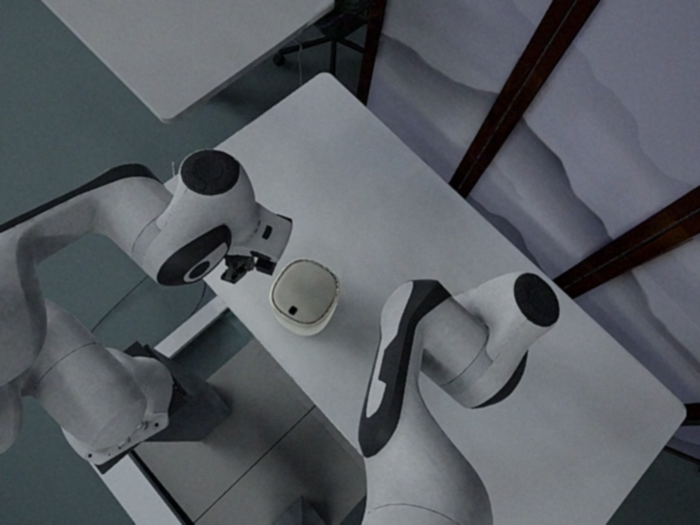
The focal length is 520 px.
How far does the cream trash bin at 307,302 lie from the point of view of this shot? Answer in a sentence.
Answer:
The cream trash bin at 307,302 has a depth from the camera of 1.02 metres.
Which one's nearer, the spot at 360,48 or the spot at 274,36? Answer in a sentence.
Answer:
Of the spot at 360,48 and the spot at 274,36, the one in front from the camera's view is the spot at 274,36.
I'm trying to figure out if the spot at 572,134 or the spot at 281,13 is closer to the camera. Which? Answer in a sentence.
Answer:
Of the spot at 572,134 and the spot at 281,13, the one in front from the camera's view is the spot at 572,134.
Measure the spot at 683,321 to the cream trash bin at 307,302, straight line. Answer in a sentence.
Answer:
The Euclidean distance from the spot at 683,321 to the cream trash bin at 307,302 measures 0.92 metres.
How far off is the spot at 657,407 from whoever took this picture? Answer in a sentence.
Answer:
The z-distance from the camera to the spot at 657,407 is 1.15 metres.
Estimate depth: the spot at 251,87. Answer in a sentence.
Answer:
From where the picture was taken, the spot at 251,87 is about 2.28 metres away.
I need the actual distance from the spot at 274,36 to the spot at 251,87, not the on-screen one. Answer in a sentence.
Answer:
The spot at 274,36 and the spot at 251,87 sit about 0.93 metres from each other.
